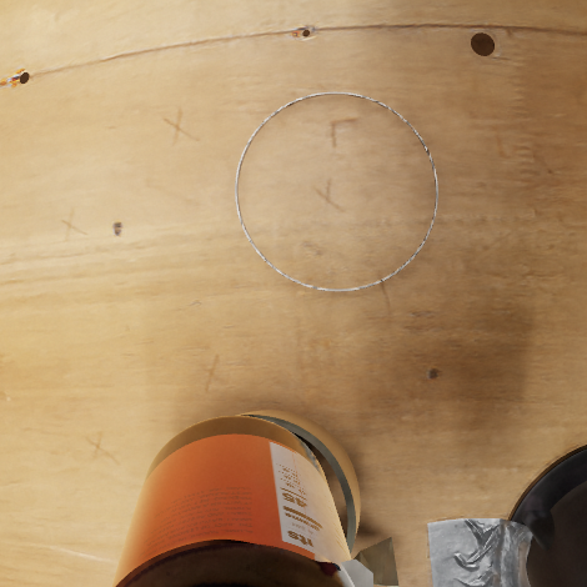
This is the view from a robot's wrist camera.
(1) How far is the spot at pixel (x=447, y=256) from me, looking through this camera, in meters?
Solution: 0.238 meters
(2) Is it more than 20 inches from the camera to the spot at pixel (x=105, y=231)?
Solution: no
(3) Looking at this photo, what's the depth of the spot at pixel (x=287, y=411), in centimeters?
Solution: 25.3 centimeters
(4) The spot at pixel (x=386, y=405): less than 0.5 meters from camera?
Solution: yes
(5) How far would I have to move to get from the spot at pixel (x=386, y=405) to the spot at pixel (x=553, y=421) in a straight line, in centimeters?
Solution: 7.1 centimeters
